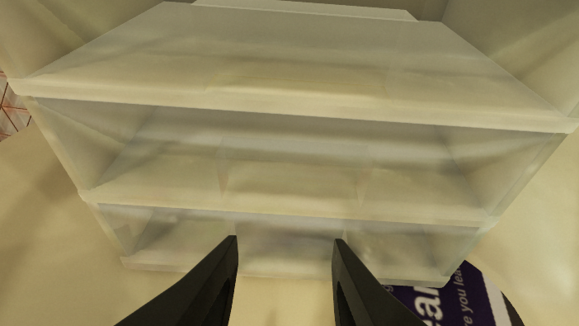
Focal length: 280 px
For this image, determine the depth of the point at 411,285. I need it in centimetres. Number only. 19.7
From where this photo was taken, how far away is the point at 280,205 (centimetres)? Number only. 15.2
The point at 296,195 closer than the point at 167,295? nope
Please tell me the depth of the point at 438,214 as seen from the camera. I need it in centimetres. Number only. 15.1
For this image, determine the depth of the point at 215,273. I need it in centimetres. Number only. 8.0
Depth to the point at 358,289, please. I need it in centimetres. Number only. 7.1
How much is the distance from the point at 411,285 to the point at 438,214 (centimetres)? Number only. 7.4
